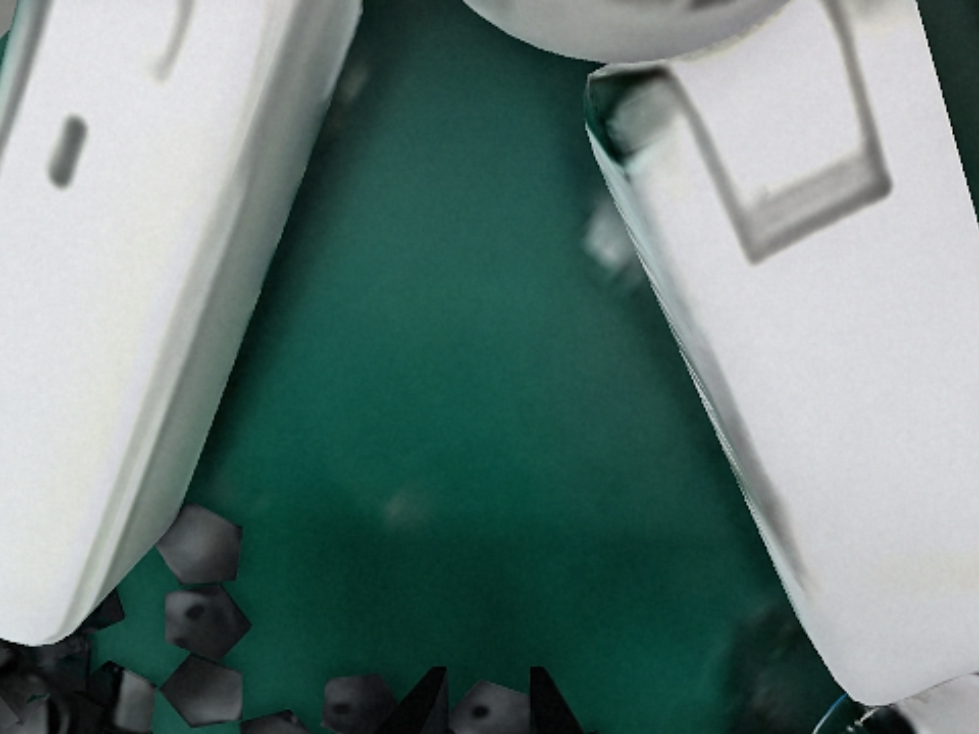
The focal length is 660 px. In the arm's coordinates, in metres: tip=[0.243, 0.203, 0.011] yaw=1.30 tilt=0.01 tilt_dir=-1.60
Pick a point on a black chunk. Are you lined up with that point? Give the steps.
Black chunk: at (58, 682)
Spot straight below the gripper: (491, 666)
Error right in the image ≈ -0.091 m
Error up in the image ≈ -0.002 m
Image right, in the arm's axes = (cos(yaw), sin(yaw)) = (cos(1.30), sin(1.30)) = (0.267, 0.964)
Image up, in the arm's axes = (-sin(yaw), cos(yaw)) = (-0.964, 0.267)
Move = error right · image right + error up · image up = -0.091 · (0.267, 0.964) + (-0.002) · (-0.964, 0.267) = (-0.022, -0.088) m
New position = tip + move = (0.243, 0.203) + (-0.022, -0.088) = (0.221, 0.115) m
Length of the move = √((-0.022)² + (-0.088)²) = 0.091 m
Lined up (within 0.02 m)? 0.091 ≥ 0.02, so no
